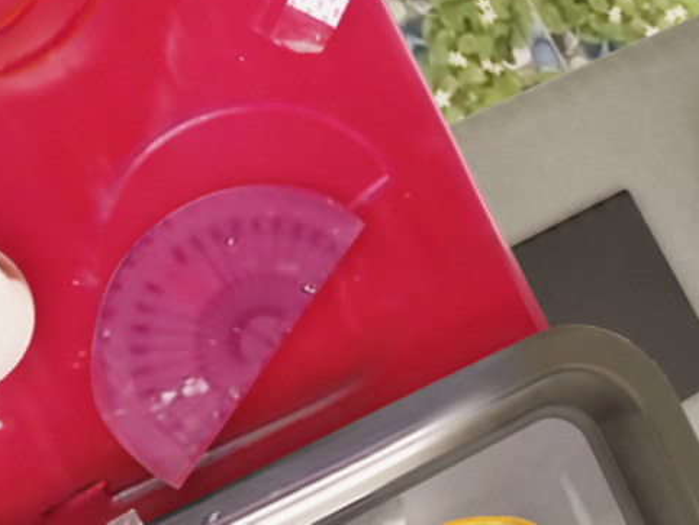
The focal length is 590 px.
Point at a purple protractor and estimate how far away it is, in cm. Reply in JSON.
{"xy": [235, 264], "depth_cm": 19.3}
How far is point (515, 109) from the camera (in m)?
0.588
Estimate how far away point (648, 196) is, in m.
0.588
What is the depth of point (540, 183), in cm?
57.2
